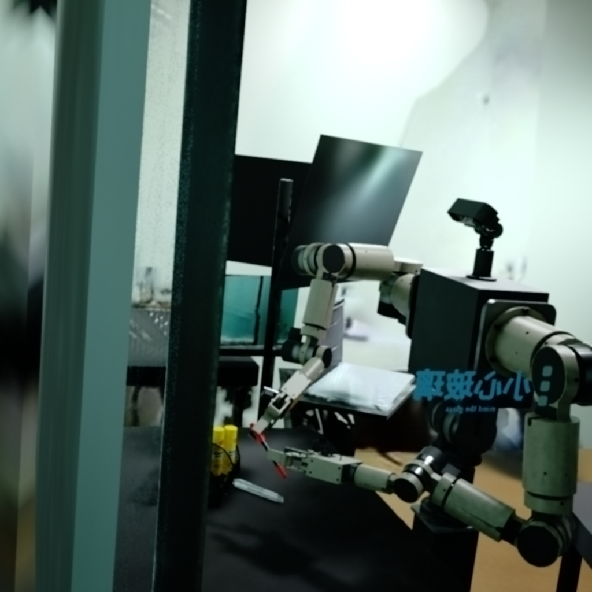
* **the surface at <330, 495> → the surface at <244, 378> length:** 1.10 m
* **Euclidean distance the black mesh pen holder @ <231, 474> to the surface at <255, 250>:** 1.12 m
* **real distance the surface at <312, 282> to the white rectangular slab @ <341, 384>:** 0.57 m
* **the surface at <367, 377> / the surface at <312, 533> distance:** 0.95 m
* **camera depth of the white rectangular slab @ <341, 384>:** 2.52 m
* **depth to the surface at <244, 378>:** 3.00 m
* **the black mesh pen holder @ <231, 474> depth from viewpoint:** 1.94 m
